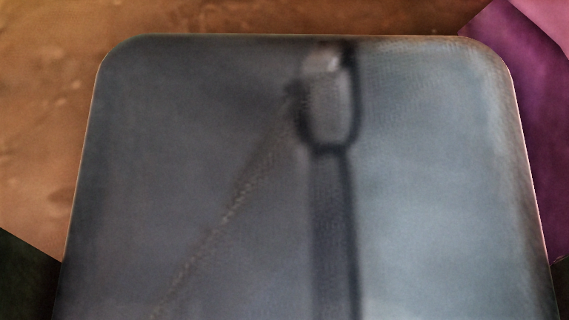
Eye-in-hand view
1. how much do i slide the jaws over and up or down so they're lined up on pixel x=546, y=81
54 mm right, 19 mm up
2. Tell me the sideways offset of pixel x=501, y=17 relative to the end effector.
47 mm right
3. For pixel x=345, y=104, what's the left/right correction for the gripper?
8 mm right
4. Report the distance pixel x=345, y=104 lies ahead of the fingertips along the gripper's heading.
10 mm
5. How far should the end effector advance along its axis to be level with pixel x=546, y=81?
38 mm
